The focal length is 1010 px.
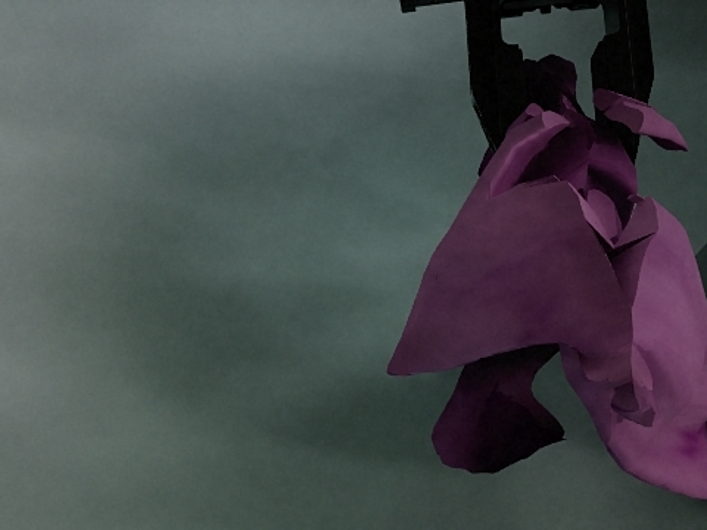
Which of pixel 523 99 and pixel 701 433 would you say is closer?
pixel 701 433

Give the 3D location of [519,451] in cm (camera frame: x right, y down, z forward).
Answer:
(3.7, 4.2, 22.7)

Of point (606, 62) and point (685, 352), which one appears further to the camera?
point (606, 62)

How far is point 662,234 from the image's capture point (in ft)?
0.712

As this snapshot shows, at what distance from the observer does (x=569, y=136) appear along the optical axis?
26.8 centimetres

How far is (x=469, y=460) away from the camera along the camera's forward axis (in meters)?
0.245

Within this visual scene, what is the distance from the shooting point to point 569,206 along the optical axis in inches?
8.67

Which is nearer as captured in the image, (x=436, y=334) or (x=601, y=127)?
(x=436, y=334)

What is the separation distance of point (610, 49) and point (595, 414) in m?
0.149

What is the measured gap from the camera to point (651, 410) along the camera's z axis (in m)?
0.201

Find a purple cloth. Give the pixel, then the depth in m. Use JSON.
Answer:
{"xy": [508, 289], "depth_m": 0.224}

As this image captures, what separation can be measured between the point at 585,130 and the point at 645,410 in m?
0.094

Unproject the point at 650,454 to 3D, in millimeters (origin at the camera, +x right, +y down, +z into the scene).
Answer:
(66, 42, 225)

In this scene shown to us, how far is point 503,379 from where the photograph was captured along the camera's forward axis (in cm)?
23.7

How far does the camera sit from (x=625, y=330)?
0.654 feet

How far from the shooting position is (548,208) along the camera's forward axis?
22.2 centimetres

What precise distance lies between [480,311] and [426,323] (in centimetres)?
2.1

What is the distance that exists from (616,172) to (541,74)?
9.8 cm
